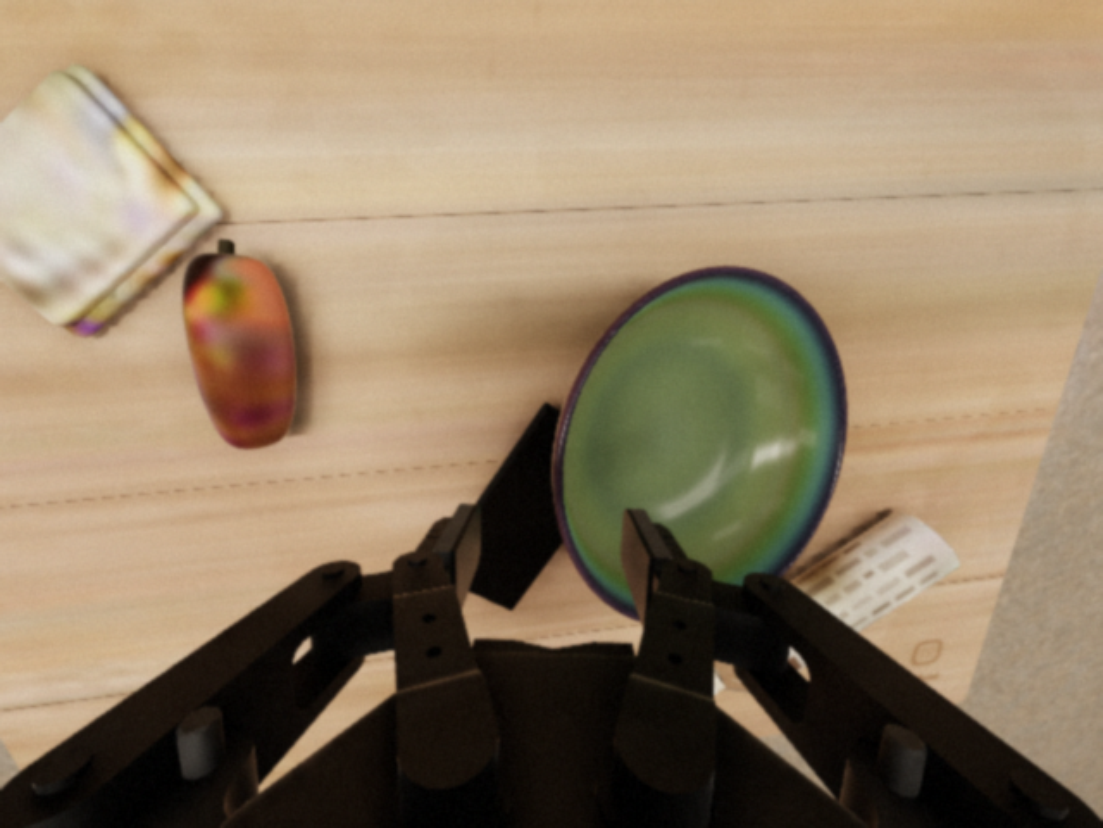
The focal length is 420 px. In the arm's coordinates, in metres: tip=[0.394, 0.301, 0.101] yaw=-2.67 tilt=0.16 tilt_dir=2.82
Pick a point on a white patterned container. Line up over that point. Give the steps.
White patterned container: pixel (909, 547)
Where the gripper would land: (528, 420)
Offset right in the picture ≈ 0.270 m
Offset up in the picture ≈ -0.083 m
Picture right, in the arm's axes = (cos(yaw), sin(yaw)) = (cos(-2.67), sin(-2.67)) = (-0.891, -0.454)
Picture up, in the arm's axes = (-sin(yaw), cos(yaw)) = (0.454, -0.891)
Move = offset right × picture right + offset up × picture up = 0.270 × (-0.891, -0.454) + (-0.083) × (0.454, -0.891) = (-0.278, -0.049) m
Target = tip + move = (0.394, 0.301) + (-0.278, -0.049) = (0.116, 0.252) m
Length of the move = √((-0.278)² + (-0.049)²) = 0.282 m
Lined up to begin with (within 0.02 m)? 0.282 ≥ 0.02, so no
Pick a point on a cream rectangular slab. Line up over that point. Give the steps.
Cream rectangular slab: pixel (131, 197)
Where the gripper would land: (528, 420)
Offset right in the picture ≈ -0.194 m
Offset up in the picture ≈ 0.119 m
Picture right, in the arm's axes = (cos(yaw), sin(yaw)) = (cos(-2.67), sin(-2.67)) = (-0.891, -0.454)
Picture up, in the arm's axes = (-sin(yaw), cos(yaw)) = (0.454, -0.891)
Move = offset right × picture right + offset up × picture up = -0.194 × (-0.891, -0.454) + 0.119 × (0.454, -0.891) = (0.227, -0.018) m
Target = tip + move = (0.394, 0.301) + (0.227, -0.018) = (0.621, 0.283) m
Length of the move = √(0.227² + (-0.018)²) = 0.228 m
Lined up to begin with (within 0.02 m)? 0.228 ≥ 0.02, so no
